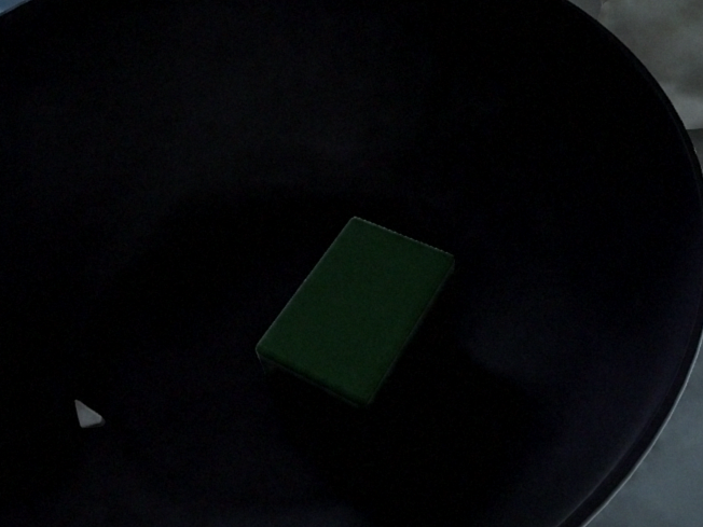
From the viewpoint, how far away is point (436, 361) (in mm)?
169

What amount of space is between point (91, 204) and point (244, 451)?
0.09 metres

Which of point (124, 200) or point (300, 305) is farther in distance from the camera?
point (124, 200)

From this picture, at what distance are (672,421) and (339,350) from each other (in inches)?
3.34

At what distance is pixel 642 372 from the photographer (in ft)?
0.39

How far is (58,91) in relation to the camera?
0.598ft

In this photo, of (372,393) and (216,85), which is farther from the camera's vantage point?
(216,85)

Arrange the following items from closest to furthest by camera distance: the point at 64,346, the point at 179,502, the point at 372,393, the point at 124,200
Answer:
the point at 372,393 < the point at 179,502 < the point at 64,346 < the point at 124,200

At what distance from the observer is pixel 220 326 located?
0.18 meters

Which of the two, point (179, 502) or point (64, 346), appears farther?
point (64, 346)

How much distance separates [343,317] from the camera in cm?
13.9

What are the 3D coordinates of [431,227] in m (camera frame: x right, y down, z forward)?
(0.023, -0.010, 0.194)

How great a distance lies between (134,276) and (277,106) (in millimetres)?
66

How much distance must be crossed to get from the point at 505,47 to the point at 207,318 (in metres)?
0.10

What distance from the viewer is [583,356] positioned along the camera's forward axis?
143 millimetres

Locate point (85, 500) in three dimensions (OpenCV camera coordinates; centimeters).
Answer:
(-5.8, 5.2, 14.8)

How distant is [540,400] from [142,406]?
96 mm

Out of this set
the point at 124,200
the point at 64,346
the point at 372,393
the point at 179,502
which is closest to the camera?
the point at 372,393

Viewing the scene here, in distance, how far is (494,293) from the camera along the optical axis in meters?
0.18

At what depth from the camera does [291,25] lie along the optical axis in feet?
0.64

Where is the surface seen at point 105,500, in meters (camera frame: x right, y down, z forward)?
(-0.055, 0.053, 0.150)

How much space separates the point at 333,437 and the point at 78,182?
0.10 metres

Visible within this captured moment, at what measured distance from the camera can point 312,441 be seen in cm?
16.2
